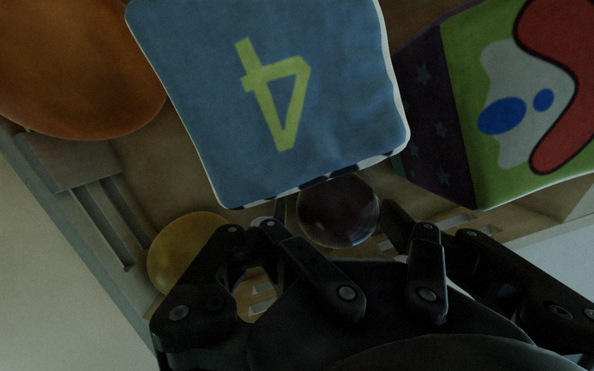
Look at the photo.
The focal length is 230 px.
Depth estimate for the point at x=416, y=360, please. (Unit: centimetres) Around 3.5 cm.
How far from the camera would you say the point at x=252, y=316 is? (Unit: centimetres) Around 15.4 cm.
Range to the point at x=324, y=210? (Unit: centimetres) Around 13.1 cm.
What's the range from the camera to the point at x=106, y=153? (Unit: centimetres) Around 15.4 cm.
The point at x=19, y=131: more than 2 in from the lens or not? Yes.
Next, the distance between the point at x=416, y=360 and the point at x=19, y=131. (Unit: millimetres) Around 181 mm.
